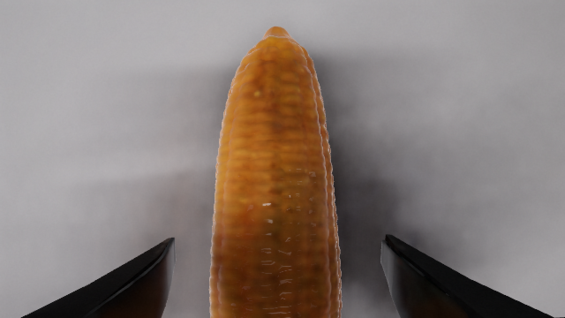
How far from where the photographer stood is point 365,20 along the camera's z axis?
6.66 inches

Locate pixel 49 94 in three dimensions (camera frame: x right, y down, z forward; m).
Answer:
(-0.108, -0.030, 0.168)

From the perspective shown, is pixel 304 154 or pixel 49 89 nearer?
pixel 304 154

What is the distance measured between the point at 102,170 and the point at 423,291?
0.141 m

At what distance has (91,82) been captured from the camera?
0.168 meters

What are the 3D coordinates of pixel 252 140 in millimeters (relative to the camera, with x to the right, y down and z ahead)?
(-10, -6, 123)

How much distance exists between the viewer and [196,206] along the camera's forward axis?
0.163 meters

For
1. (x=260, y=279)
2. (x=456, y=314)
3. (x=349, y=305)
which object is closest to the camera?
(x=456, y=314)

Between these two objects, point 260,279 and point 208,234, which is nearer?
point 260,279

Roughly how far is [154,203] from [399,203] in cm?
11.0

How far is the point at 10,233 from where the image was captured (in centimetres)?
16.3

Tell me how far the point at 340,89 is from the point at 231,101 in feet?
0.186

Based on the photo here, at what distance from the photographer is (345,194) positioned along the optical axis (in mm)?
163

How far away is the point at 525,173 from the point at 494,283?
5.1 centimetres

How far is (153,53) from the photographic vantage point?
0.169 metres

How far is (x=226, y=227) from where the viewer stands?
4.75 inches

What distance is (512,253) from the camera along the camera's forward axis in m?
0.160
